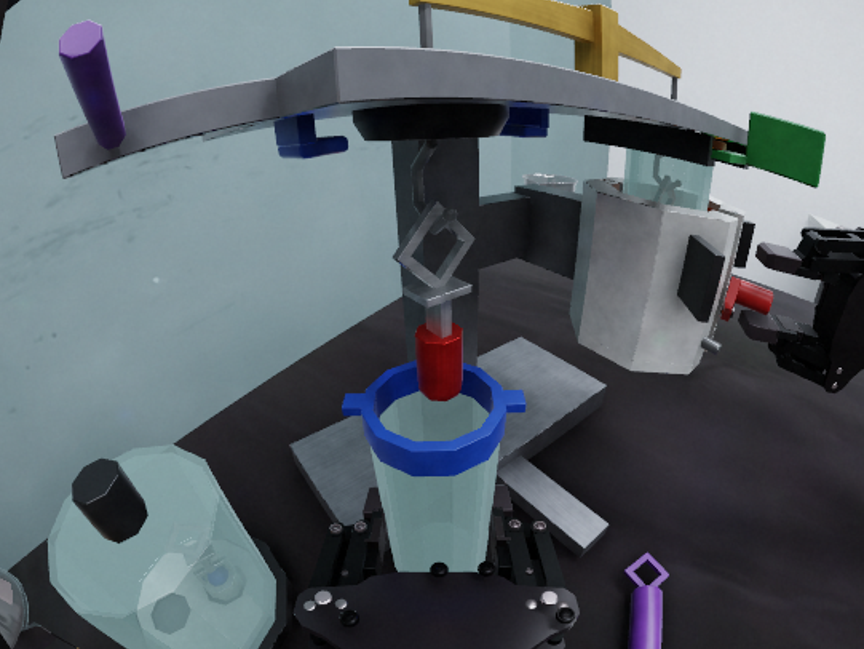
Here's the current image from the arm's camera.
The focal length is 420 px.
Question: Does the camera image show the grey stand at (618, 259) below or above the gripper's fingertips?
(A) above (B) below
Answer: (A)

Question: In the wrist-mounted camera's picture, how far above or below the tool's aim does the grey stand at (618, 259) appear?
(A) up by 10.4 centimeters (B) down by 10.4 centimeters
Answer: (A)

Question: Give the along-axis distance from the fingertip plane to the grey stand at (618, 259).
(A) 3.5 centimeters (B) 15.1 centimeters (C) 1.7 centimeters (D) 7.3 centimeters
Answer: (A)

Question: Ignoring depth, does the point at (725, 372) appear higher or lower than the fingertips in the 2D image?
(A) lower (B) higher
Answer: (B)

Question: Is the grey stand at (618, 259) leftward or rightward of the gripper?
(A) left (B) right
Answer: (B)

